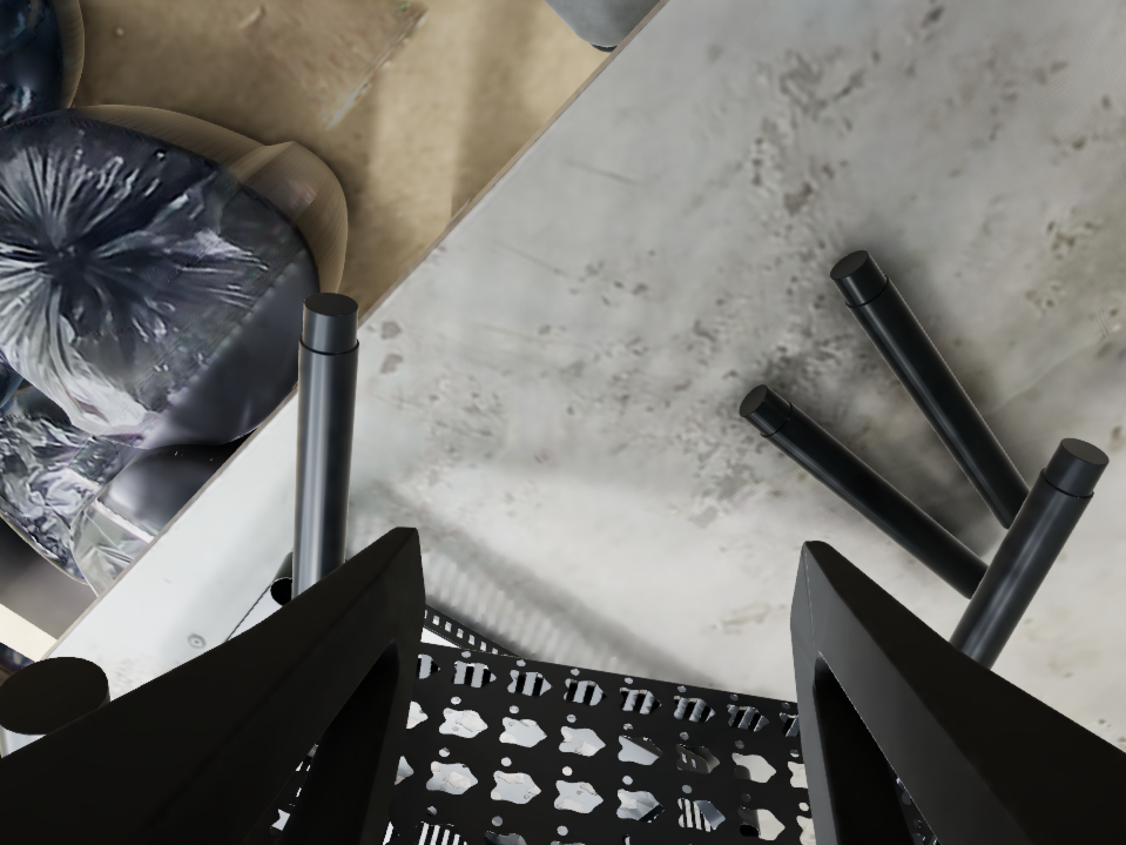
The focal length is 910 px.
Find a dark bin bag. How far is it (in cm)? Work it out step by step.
Position in the image: (63, 222)
Edges: (79, 427), (158, 108)
Span in the image = sqrt((158 - 79)**2 + (427 - 108)**2) = 329 px
Real span ~ 31.5 cm
Depth = focal length * real span / span in the image = 910 * 31.5 / 329 = 87.1 cm
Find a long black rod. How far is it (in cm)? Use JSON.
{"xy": [776, 429], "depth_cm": 34.5}
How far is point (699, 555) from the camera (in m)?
0.399
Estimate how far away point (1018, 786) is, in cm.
6.1
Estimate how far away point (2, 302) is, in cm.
87.4
